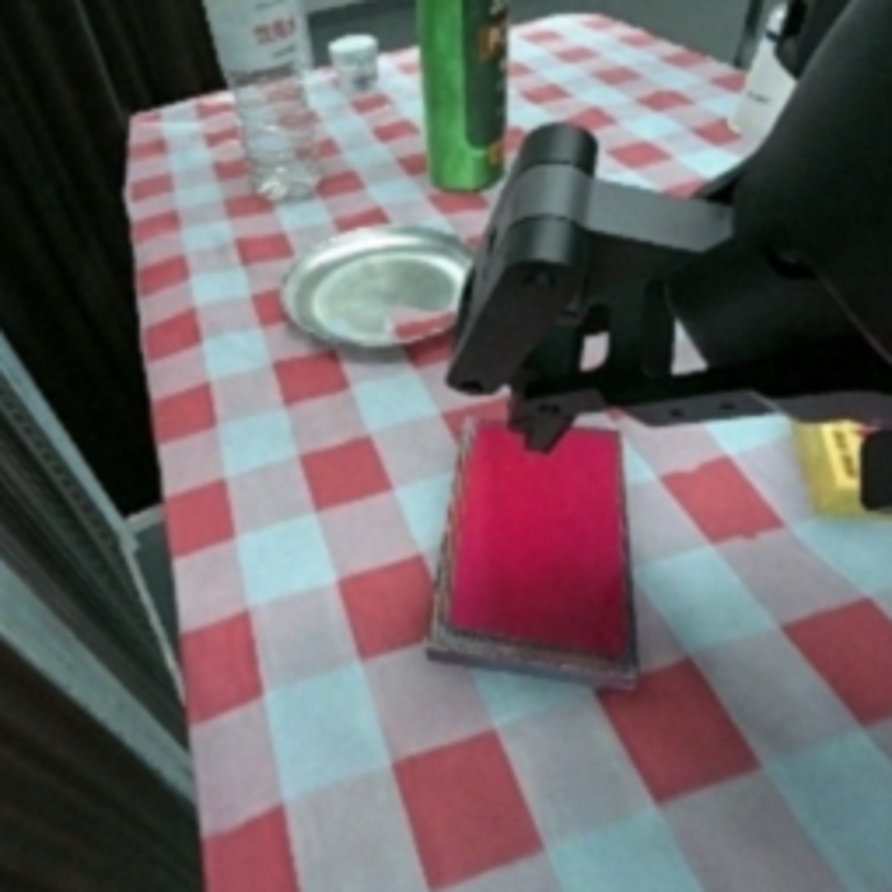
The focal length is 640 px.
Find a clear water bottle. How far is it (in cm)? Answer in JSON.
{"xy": [281, 134], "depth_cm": 51.1}
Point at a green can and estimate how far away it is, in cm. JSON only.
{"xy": [470, 110], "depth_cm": 48.0}
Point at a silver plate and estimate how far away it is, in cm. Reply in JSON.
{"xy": [337, 267], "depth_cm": 46.8}
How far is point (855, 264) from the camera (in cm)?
6.8
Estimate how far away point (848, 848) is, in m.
0.201
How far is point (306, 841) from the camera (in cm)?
21.6
